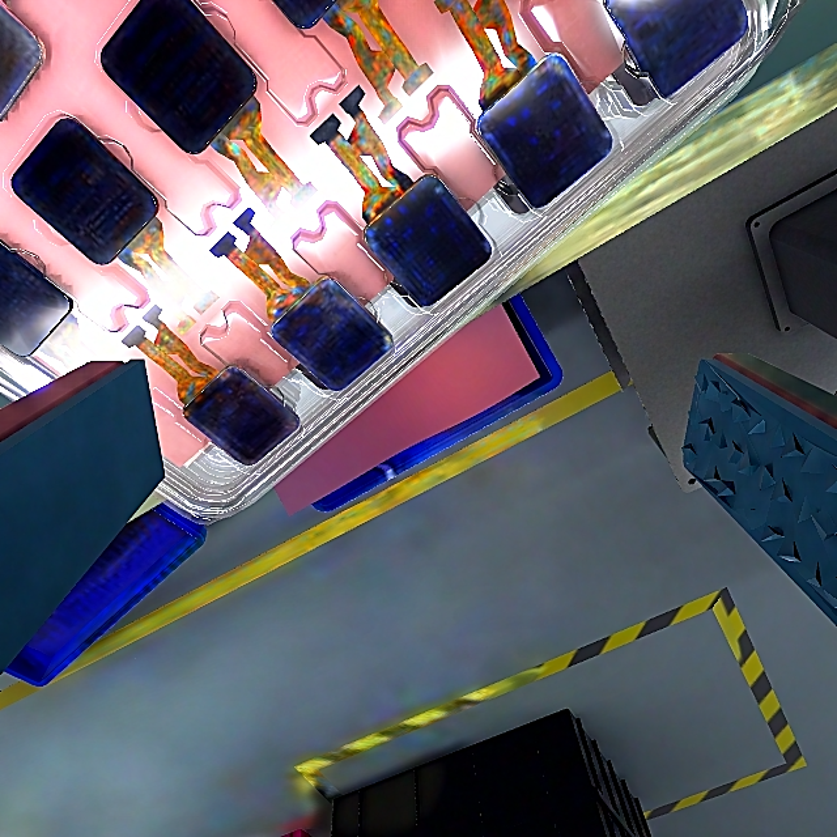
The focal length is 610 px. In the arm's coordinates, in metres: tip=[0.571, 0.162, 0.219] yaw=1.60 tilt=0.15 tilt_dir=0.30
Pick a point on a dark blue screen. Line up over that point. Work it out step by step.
Dark blue screen: pixel (199, 59)
Where the gripper would land: (398, 227)
Gap right in the image ≈ -0.061 m
Gap up in the image ≈ 0.052 m
Image right, in the arm's axes = (cos(yaw), sin(yaw)) = (cos(1.60), sin(1.60)) = (-0.029, 1.000)
Image up, in the arm's axes = (-sin(yaw), cos(yaw)) = (-1.000, -0.029)
Move = gap right × image right + gap up × image up = -0.061 × (-0.029, 1.000) + 0.052 × (-1.000, -0.029) = (-0.050, -0.063) m
Target = tip + move = (0.571, 0.162) + (-0.050, -0.063) = (0.521, 0.099) m
Length of the move = √((-0.050)² + (-0.063)²) = 0.080 m
Lined up before the move (within 0.02 m)? 0.080 ≥ 0.02, so no
